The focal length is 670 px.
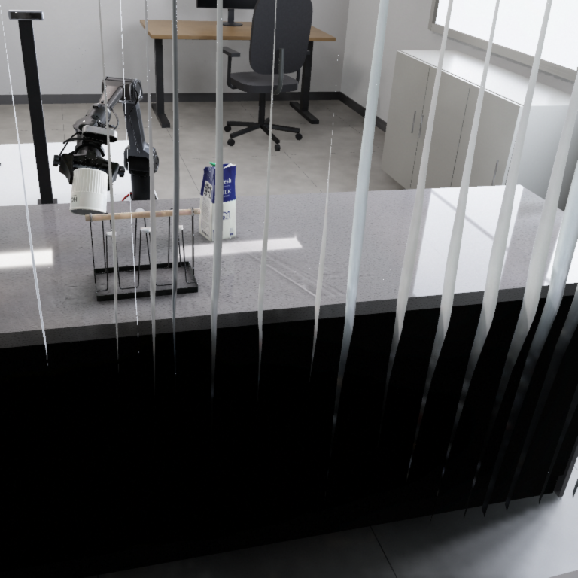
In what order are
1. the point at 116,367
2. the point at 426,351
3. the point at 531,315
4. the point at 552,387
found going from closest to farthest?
the point at 116,367
the point at 531,315
the point at 426,351
the point at 552,387

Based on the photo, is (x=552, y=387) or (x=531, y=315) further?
(x=552, y=387)

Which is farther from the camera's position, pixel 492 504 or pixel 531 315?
pixel 492 504

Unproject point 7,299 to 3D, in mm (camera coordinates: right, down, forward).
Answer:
(-609, 22, 1444)

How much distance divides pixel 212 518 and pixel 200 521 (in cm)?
3.3

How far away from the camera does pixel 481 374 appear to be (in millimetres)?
1823

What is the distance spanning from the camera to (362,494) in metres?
1.939

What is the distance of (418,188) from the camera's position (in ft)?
4.595

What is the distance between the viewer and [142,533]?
178.0 centimetres

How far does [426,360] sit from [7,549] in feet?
3.830

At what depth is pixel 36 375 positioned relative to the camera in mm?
1458

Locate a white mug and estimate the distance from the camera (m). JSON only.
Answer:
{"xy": [80, 190], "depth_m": 1.493}

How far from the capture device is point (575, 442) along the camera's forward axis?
2.085m

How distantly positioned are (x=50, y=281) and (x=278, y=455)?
0.734 meters

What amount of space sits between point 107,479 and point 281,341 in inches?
22.07

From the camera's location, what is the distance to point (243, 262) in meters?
1.664

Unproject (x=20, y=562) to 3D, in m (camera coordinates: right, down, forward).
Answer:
(-0.689, 0.703, 1.717)

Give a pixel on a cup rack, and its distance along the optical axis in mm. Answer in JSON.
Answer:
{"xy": [89, 216], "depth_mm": 1417}

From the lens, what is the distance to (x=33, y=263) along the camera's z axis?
1.211m
